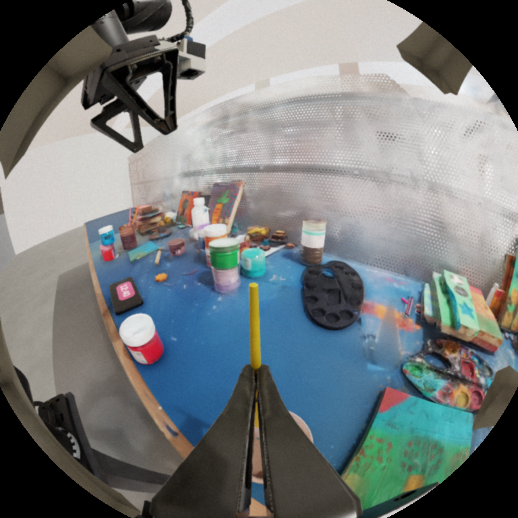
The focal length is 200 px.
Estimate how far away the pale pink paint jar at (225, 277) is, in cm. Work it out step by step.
Actual size ≈ 5.8 cm
Edges: (213, 279), (240, 276)
Size in the image = √((240 - 213)² + (279 - 276)²) = 27 px
Distance = focal length × actual size / size in the image = 200 × 5.8 / 27 = 43.0 cm
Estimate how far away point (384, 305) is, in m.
0.356
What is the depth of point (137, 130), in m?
0.174
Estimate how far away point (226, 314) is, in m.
0.362
